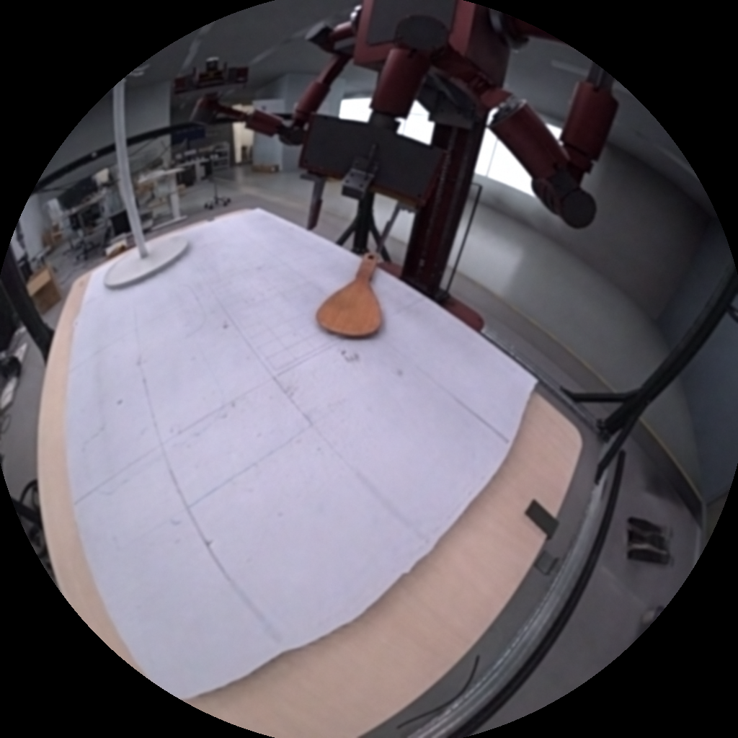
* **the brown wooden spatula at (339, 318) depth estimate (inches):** 11.7
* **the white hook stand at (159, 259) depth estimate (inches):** 14.2
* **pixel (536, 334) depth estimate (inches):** 61.7
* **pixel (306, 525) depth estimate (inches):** 6.2
